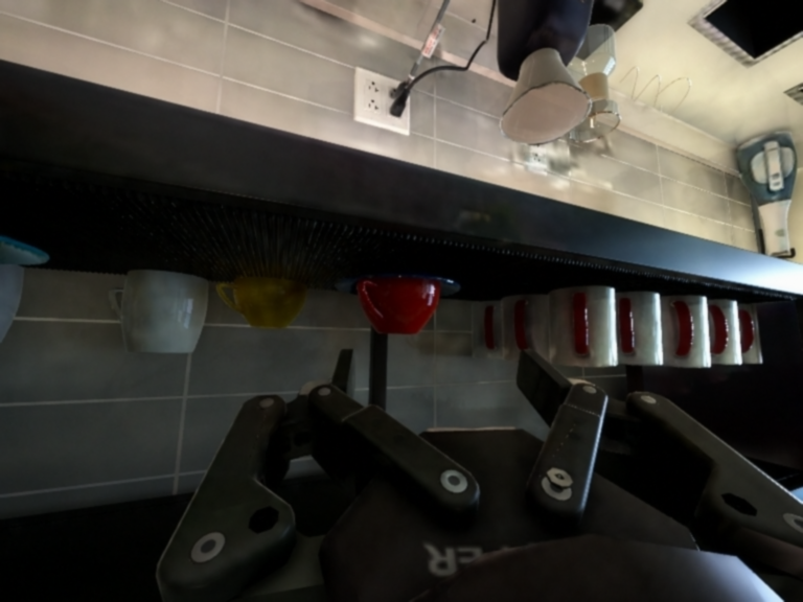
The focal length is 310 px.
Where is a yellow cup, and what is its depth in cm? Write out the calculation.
Location: (265, 309)
Endpoints: (261, 277), (261, 327)
Size in pixels = 327 - 277 = 50 px
Real size ≈ 6.7 cm
Distance = focal length × real size / size in pixels = 310 × 6.7 / 50 = 41.5 cm
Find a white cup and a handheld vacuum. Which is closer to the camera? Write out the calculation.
White cup: at (163, 315), depth ≈ 35.3 cm
Handheld vacuum: at (777, 172), depth ≈ 103.1 cm
Depths: 35.3 < 103.1
Closer: white cup
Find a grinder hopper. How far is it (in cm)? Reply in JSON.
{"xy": [566, 106], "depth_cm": 52.1}
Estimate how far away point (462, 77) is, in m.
0.709
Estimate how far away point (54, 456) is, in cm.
38.1
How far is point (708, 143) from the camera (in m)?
1.077
